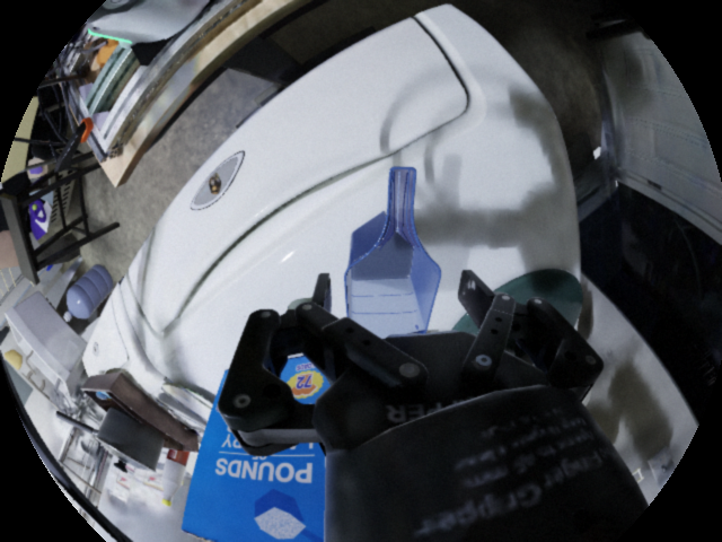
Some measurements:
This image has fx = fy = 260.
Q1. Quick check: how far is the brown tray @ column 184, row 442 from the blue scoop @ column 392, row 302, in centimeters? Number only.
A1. 65.4

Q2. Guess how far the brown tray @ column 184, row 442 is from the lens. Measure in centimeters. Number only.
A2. 43.2

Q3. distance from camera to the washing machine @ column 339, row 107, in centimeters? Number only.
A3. 19.8

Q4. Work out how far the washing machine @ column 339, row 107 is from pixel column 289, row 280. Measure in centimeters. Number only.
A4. 16.9

